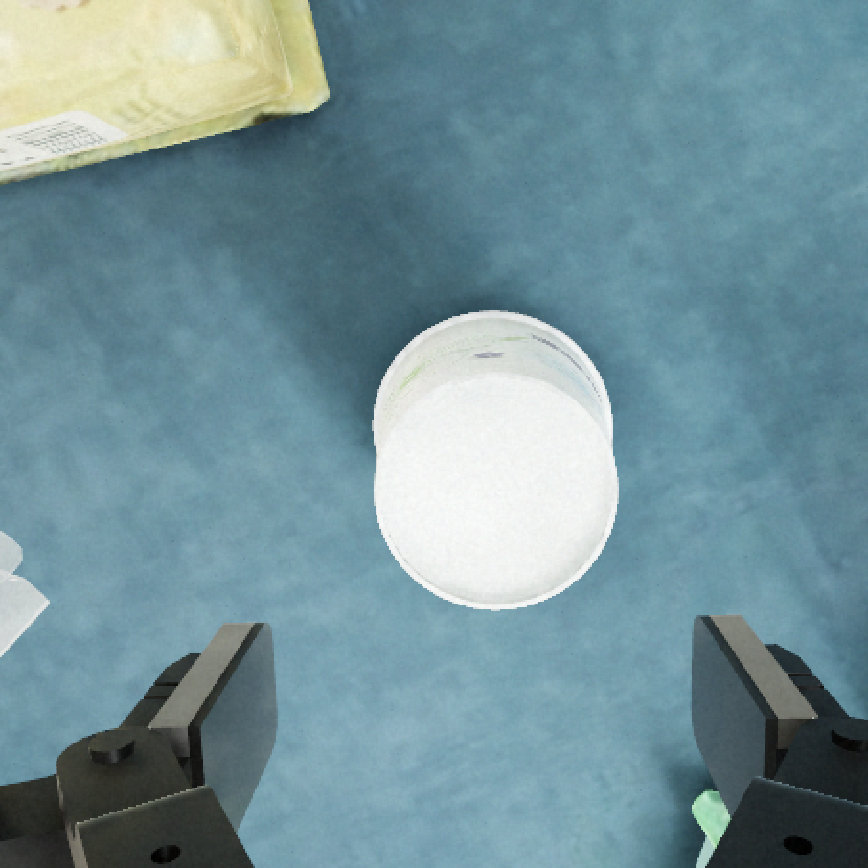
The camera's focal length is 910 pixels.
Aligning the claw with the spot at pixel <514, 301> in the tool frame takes 0.4 inches to the right and 2.2 inches up.
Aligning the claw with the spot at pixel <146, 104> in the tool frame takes 3.3 inches to the left and 4.2 inches up.
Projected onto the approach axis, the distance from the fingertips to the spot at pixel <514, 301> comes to 5.3 inches.
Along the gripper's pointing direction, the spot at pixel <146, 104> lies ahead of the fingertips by 3.8 inches.
